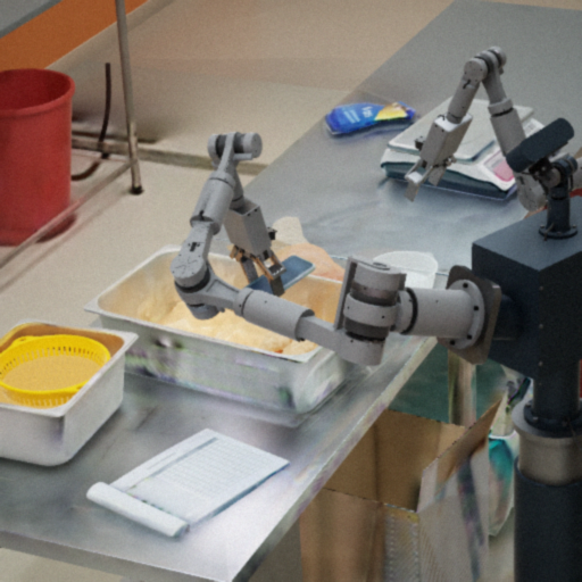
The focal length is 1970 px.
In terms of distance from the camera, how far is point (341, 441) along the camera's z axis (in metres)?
3.697

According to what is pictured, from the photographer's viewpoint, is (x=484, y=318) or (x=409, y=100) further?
(x=409, y=100)

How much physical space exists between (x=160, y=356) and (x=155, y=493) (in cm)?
41.6

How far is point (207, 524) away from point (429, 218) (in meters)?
1.316

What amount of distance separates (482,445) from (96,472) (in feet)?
3.195

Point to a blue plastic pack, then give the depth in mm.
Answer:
(355, 119), 5065 mm

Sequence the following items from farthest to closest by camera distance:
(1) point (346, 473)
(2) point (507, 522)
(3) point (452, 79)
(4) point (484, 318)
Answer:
(3) point (452, 79), (2) point (507, 522), (1) point (346, 473), (4) point (484, 318)

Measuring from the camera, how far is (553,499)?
11.836 ft

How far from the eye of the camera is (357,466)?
14.321 feet

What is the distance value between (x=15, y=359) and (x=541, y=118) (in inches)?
70.69

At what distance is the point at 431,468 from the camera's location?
13.092 feet

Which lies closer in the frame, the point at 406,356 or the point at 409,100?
the point at 406,356

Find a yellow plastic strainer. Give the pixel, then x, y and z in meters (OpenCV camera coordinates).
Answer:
(93, 344), at (-0.384, 0.105, 3.838)

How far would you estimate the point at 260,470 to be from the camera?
3607mm

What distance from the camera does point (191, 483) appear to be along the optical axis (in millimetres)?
3569

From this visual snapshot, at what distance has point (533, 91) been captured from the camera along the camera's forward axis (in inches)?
206.08

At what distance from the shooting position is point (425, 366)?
16.267 feet

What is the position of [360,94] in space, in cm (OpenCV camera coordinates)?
(18.7, -52.5, 527.5)

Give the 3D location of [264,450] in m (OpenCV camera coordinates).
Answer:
(-0.050, 0.299, 3.682)
